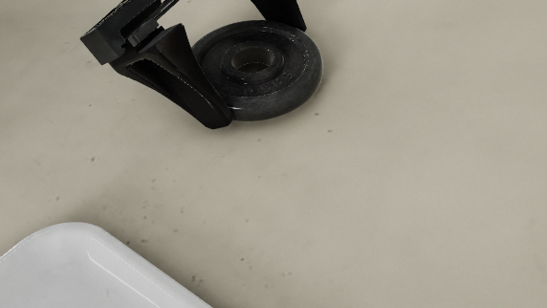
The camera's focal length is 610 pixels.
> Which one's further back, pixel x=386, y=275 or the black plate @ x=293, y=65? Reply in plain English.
That's the black plate @ x=293, y=65.
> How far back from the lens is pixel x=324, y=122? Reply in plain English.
About 0.376 m.
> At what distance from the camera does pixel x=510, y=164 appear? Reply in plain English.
Estimated at 0.338 m.
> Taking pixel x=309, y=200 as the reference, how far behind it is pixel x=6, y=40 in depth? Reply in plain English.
About 0.141 m.
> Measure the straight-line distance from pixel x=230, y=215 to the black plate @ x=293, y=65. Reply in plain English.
Somewhere around 0.119 m.
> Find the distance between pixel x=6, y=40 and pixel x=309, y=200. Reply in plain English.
I get 0.292 m.
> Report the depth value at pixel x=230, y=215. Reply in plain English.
Maybe 0.334 m.
